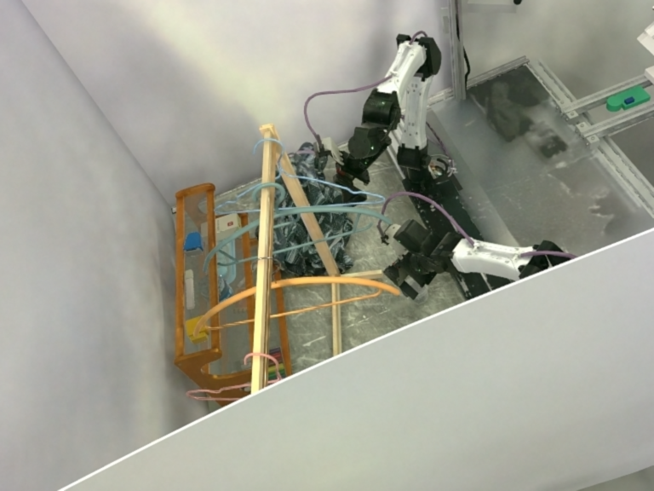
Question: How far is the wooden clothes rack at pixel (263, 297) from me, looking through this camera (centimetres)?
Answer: 99.3 cm.

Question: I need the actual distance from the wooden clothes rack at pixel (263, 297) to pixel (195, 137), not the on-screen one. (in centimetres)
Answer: 97.7 cm.

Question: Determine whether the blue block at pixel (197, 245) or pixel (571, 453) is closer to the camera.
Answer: Pixel (571, 453).

